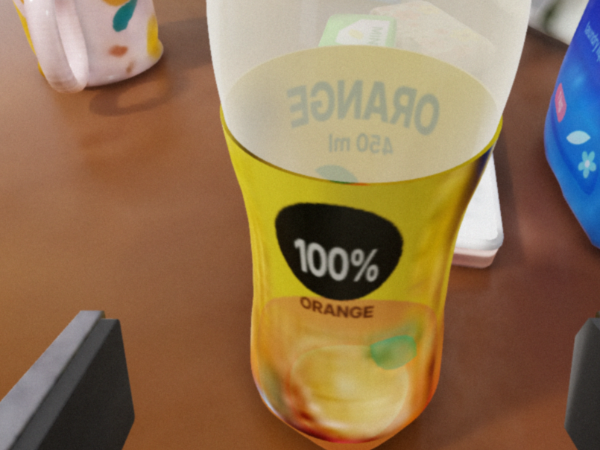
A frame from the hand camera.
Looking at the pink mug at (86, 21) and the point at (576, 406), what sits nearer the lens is the point at (576, 406).
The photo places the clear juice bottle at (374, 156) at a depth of 9.4 cm.
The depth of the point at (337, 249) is 11.4 cm.
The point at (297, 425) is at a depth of 16.7 cm.
